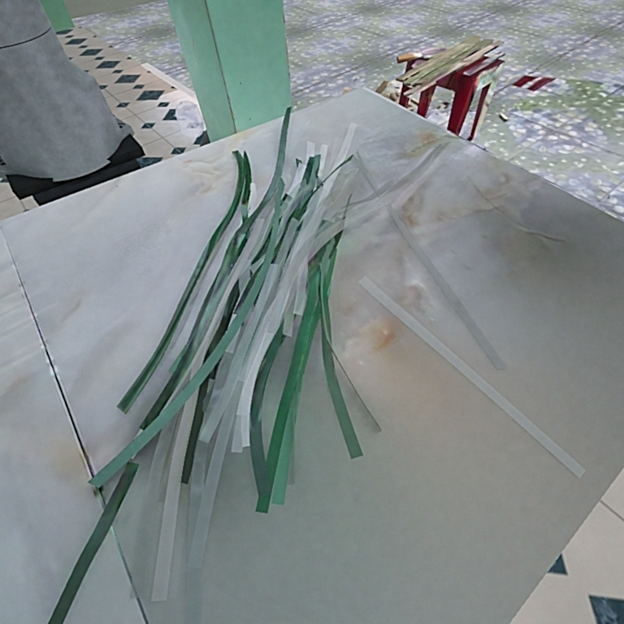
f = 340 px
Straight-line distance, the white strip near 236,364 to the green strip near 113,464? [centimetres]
approximately 11.3 cm
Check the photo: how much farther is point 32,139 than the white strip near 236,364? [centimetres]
approximately 12.0 cm
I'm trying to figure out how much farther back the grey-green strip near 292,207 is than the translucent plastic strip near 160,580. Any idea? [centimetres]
approximately 19.2 cm
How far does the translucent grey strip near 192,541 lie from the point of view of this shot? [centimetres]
approximately 22.6 cm
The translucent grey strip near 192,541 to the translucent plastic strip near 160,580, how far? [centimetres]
approximately 2.6 cm
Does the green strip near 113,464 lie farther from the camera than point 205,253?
no
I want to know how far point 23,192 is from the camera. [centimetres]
approximately 44.2 cm
